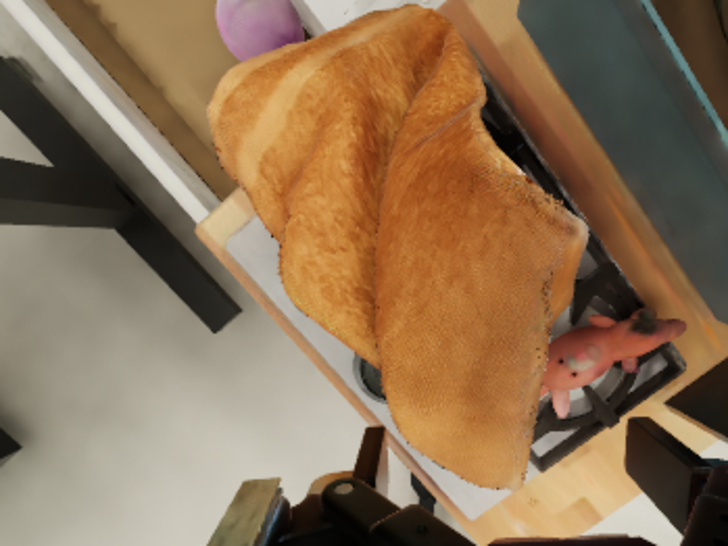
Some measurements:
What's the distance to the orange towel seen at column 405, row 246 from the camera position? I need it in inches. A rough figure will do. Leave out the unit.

7

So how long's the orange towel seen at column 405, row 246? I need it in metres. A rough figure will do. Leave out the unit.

0.21

